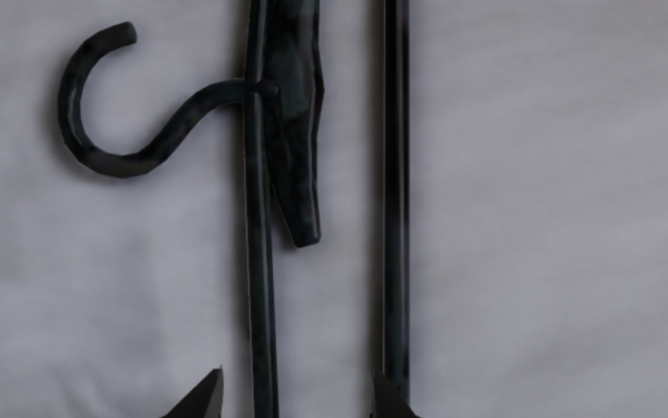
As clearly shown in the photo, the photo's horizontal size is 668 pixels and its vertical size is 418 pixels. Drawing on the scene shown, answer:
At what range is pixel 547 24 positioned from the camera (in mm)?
237

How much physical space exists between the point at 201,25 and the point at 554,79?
4.20 inches

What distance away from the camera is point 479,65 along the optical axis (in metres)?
0.239

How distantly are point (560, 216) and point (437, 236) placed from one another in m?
0.034

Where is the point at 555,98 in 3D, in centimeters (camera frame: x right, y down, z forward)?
(6.2, -3.1, 23.4)

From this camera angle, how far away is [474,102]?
238mm

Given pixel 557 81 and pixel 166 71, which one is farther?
pixel 166 71

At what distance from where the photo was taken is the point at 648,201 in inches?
8.86

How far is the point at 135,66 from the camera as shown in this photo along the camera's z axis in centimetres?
25.9

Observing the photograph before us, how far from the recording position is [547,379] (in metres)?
0.224

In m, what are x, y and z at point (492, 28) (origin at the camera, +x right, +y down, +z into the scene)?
(0.045, -0.052, 0.240)

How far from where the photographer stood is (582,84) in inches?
9.17

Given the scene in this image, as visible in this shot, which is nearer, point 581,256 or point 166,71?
point 581,256

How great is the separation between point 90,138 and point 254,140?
5.5cm

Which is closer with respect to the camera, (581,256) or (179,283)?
(581,256)

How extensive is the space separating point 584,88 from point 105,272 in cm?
14.9

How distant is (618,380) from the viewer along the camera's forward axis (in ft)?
0.724

